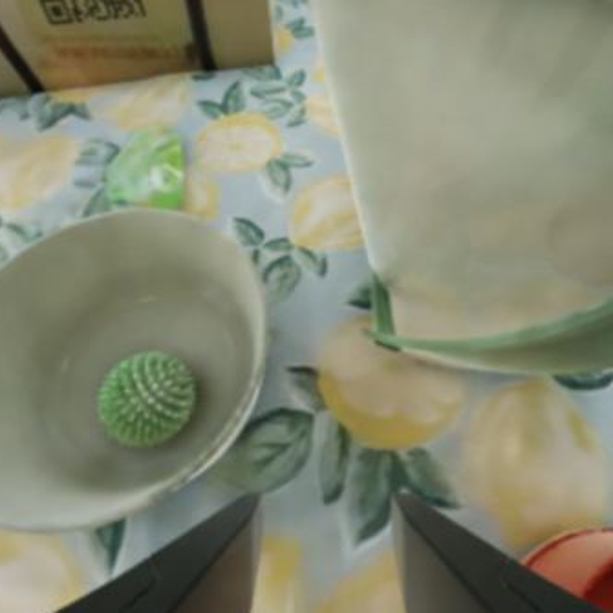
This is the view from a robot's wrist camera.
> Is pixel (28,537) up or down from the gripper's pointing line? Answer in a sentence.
For pointing at pixel (28,537), the required vertical shift in the end effector's frame is down.
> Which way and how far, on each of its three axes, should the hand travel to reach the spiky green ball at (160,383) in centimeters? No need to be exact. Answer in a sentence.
The displacement from the fingertips to the spiky green ball at (160,383) in the end-effector frame is 8 centimetres to the left, 1 centimetre up and 10 centimetres forward.
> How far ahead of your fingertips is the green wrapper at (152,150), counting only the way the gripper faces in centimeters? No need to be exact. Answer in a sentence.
Ignoring sideways offset, the green wrapper at (152,150) is ahead of the fingertips along the gripper's axis by 22 centimetres.
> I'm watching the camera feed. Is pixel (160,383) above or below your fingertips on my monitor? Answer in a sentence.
In the frame, pixel (160,383) is above the fingertips.
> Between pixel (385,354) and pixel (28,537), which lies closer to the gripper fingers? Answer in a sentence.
Weighing pixel (385,354) against pixel (28,537), the one closer to the hand is pixel (385,354).
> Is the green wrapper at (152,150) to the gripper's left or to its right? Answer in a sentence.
To center on the green wrapper at (152,150), the arm must translate left.
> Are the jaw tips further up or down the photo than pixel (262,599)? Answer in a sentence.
The jaw tips are further up in the photo.
